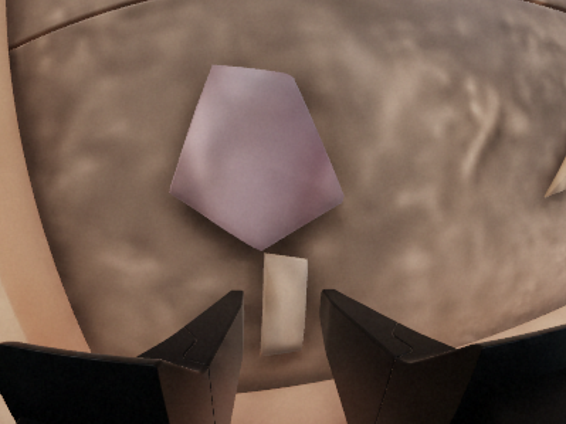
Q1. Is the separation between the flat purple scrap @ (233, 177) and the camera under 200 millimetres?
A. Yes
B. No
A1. A.

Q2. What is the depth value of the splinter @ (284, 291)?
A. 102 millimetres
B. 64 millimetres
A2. A.

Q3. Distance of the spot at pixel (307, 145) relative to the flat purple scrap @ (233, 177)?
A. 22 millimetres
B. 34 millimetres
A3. A.

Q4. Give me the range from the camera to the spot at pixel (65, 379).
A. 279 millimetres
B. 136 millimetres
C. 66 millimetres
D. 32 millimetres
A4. D.

